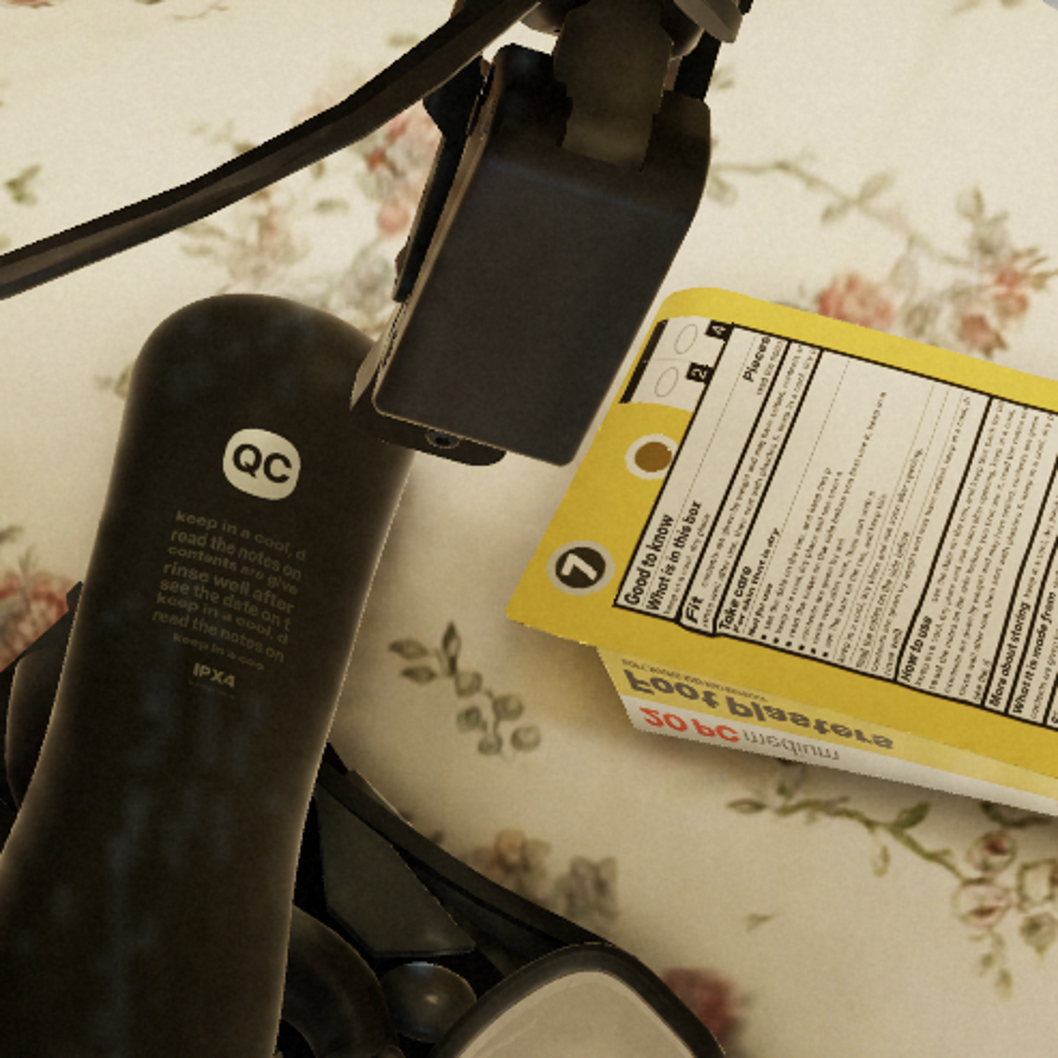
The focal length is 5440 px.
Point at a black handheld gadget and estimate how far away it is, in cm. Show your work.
Pixel: (267, 526)
Endpoints: (62, 665), (330, 729)
Apparent span = √((330 - 62)² + (729 - 665)²) = 276 px
Physical span ≈ 4.6 cm
Depth = focal length · physical span / apparent span = 5440 · 4.6 / 276 = 90.7 cm
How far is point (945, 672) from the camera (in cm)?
90.2
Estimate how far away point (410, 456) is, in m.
0.947
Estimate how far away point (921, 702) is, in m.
0.898
